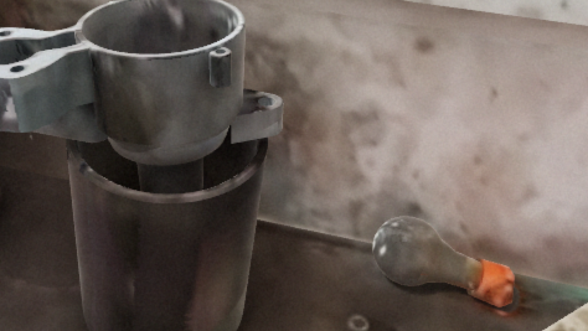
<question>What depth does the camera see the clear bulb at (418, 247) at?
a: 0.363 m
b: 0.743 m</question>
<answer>a</answer>
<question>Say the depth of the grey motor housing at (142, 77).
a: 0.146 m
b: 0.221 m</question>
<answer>b</answer>
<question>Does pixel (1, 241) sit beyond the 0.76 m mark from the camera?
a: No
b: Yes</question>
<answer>a</answer>
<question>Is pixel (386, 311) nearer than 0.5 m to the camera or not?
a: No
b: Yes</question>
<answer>b</answer>
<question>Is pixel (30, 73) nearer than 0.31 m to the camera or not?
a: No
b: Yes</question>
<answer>b</answer>
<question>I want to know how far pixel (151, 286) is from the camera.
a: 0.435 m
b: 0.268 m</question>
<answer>b</answer>
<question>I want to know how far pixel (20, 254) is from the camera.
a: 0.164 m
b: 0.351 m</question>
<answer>b</answer>
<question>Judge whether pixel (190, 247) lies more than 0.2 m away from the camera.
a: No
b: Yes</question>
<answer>b</answer>
